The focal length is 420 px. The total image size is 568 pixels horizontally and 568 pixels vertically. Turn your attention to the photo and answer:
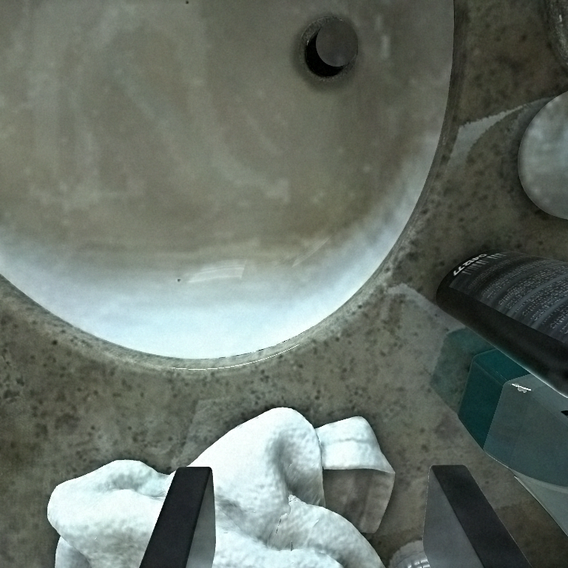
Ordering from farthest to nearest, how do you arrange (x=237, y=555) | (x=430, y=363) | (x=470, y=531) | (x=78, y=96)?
1. (x=78, y=96)
2. (x=430, y=363)
3. (x=237, y=555)
4. (x=470, y=531)

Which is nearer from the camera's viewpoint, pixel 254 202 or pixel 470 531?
pixel 470 531

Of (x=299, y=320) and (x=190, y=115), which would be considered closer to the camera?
(x=299, y=320)

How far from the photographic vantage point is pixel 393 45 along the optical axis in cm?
34.6

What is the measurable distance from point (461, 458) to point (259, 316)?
6.98 inches

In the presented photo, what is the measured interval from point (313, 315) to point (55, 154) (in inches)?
9.74

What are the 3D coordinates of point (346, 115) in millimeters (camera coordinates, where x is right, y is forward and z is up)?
(57, 381, 153)

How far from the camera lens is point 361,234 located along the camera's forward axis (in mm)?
346

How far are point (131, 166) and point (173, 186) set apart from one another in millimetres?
38

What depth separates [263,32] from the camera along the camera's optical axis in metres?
0.366

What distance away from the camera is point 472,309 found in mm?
217

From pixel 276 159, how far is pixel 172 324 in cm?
17.7

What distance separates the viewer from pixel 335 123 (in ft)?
1.254

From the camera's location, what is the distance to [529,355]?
16.7cm

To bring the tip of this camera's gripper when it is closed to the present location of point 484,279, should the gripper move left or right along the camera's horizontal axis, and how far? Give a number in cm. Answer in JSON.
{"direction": "right", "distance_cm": 9.9}

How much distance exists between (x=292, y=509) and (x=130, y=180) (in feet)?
0.943

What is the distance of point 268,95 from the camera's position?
37.6 cm

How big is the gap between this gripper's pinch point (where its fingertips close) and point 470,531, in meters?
0.033

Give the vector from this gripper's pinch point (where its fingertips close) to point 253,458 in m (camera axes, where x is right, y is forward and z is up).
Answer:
(-0.024, 0.141, -0.050)

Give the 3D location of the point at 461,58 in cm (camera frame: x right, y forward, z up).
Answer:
(10.3, 24.2, 13.0)

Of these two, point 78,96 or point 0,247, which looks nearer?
point 0,247

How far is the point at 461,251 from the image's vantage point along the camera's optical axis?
0.263m

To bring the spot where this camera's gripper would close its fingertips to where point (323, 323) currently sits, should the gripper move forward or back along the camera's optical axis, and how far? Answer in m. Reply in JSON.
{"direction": "forward", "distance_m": 0.189}

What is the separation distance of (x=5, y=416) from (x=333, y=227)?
0.937 ft

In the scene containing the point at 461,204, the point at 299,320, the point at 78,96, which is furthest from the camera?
the point at 78,96

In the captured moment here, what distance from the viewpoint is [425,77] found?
29.8cm

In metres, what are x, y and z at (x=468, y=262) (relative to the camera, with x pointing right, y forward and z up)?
(0.112, 0.253, 0.013)
